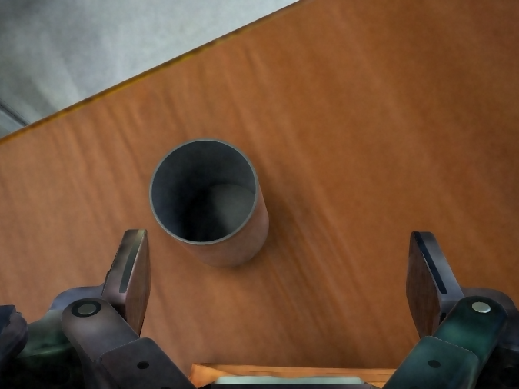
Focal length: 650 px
Input: Estimate the grey cylinder's real width, not how big it looks in the image.
Output: Approx. 0.043 m.
Input: What depth would a depth sensor at the camera report for the grey cylinder?
Output: Approx. 0.314 m.
